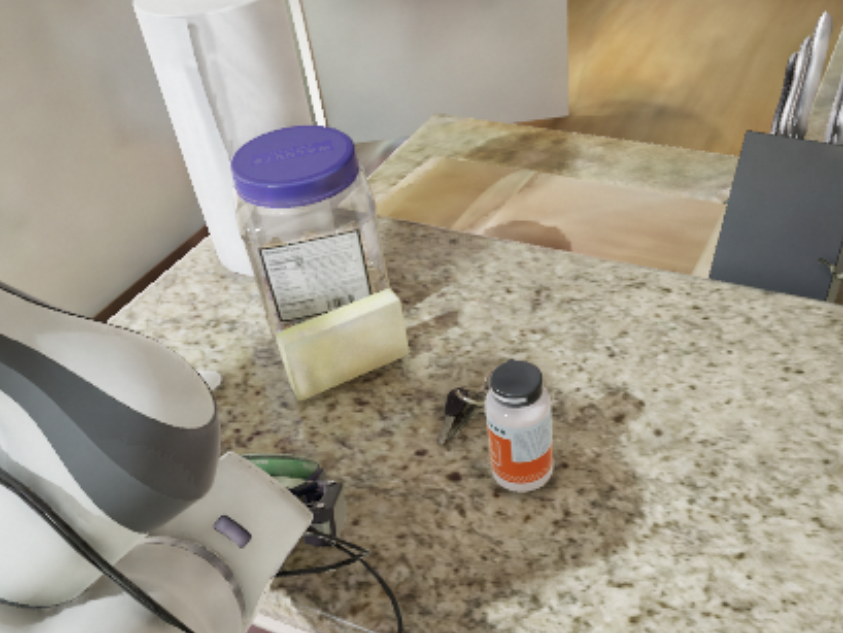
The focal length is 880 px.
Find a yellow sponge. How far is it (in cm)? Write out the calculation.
Position in the image: (365, 332)
Edge pixels: (284, 367), (403, 321)
Size in pixels = √((403 − 284)² + (367 − 321)²) = 128 px
Real size ≈ 11.8 cm
Depth = focal length × real size ÷ size in pixels = 880 × 11.8 ÷ 128 = 81.1 cm
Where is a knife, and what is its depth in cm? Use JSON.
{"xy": [802, 100], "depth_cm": 88.8}
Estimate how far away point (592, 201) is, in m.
1.210
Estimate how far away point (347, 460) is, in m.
0.751
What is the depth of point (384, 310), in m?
0.801
